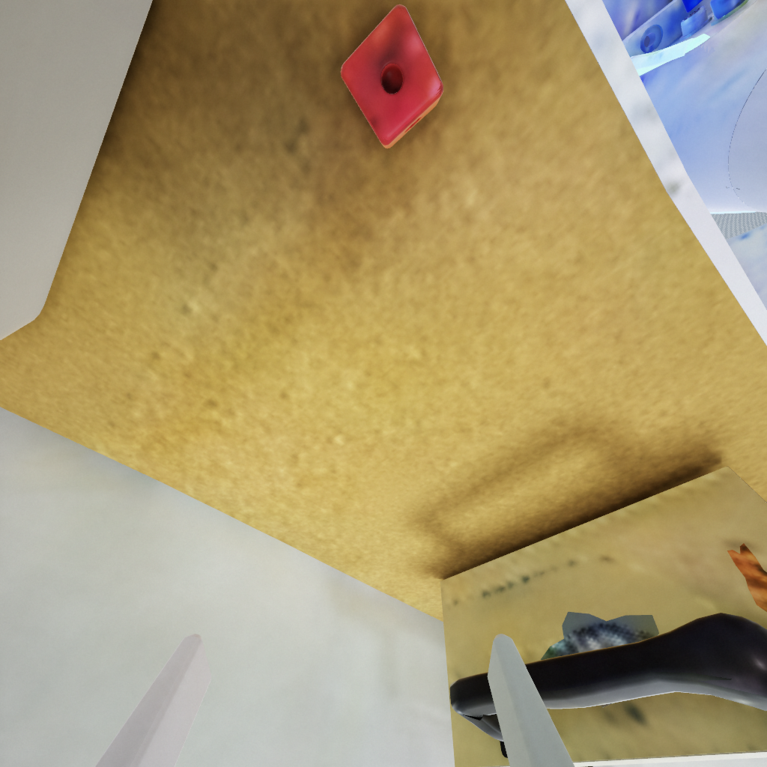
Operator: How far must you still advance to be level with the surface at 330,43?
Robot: 13.7 cm
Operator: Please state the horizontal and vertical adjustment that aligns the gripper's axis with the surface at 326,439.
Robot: left 4.4 cm, down 4.3 cm
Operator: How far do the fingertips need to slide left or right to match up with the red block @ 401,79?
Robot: right 1.7 cm
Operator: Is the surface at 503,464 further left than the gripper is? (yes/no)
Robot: no
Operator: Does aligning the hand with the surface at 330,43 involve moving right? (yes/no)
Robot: no
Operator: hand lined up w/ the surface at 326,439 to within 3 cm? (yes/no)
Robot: no
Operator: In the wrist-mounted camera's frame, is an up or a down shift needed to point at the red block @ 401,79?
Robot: up
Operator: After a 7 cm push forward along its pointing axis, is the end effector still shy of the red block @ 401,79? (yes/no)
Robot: yes
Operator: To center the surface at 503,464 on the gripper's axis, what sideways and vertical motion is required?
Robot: right 12.5 cm, down 7.0 cm
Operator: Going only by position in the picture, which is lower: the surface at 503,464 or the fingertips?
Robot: the fingertips
